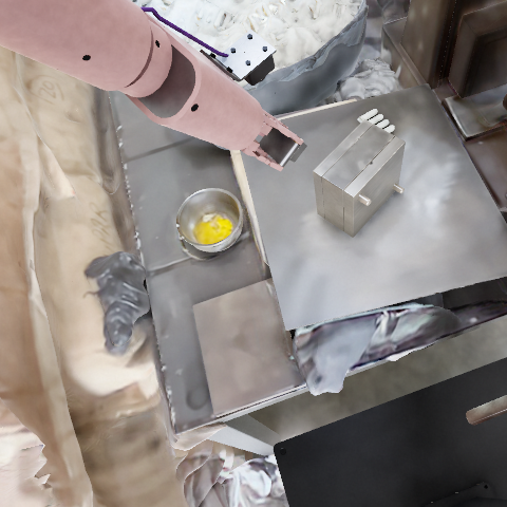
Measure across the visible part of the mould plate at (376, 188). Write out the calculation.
True size ≈ 10.4 cm
Opposite edges: (344, 218), (403, 153)
Apparent size = √((403 - 344)² + (218 - 153)²) = 88 px
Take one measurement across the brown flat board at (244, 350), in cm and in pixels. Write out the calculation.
True size ≈ 15.7 cm
Opposite edges: (225, 293), (261, 401)
Apparent size = √((261 - 225)² + (401 - 293)²) = 114 px
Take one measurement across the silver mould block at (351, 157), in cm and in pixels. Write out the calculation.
True size ≈ 13.0 cm
Opposite edges: (320, 216), (370, 122)
Apparent size = √((370 - 320)² + (216 - 122)²) = 106 px
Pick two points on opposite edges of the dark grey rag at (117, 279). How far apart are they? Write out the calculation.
True size ≈ 10.2 cm
Opposite edges: (108, 256), (135, 322)
Apparent size = √((135 - 108)² + (322 - 256)²) = 71 px
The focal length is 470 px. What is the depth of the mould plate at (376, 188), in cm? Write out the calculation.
Depth = focal length · true size / apparent size = 470 · 10.4 / 88 = 55.5 cm
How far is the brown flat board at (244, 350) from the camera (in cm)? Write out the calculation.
Depth = focal length · true size / apparent size = 470 · 15.7 / 114 = 64.7 cm
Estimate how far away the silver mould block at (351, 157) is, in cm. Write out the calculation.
Depth = focal length · true size / apparent size = 470 · 13.0 / 106 = 57.6 cm
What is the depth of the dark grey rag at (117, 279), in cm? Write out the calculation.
Depth = focal length · true size / apparent size = 470 · 10.2 / 71 = 67.5 cm
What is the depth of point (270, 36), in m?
0.689
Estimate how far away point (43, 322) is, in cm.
55.3
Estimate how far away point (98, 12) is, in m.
0.210
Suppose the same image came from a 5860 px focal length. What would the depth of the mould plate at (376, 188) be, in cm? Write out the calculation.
Depth = focal length · true size / apparent size = 5860 · 10.4 / 88 = 692.5 cm
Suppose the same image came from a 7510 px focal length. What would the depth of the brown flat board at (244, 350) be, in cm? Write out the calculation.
Depth = focal length · true size / apparent size = 7510 · 15.7 / 114 = 1034.3 cm
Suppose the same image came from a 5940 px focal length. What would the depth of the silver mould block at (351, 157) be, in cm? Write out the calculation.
Depth = focal length · true size / apparent size = 5940 · 13.0 / 106 = 728.5 cm
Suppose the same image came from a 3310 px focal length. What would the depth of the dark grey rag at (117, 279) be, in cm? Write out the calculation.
Depth = focal length · true size / apparent size = 3310 · 10.2 / 71 = 475.5 cm
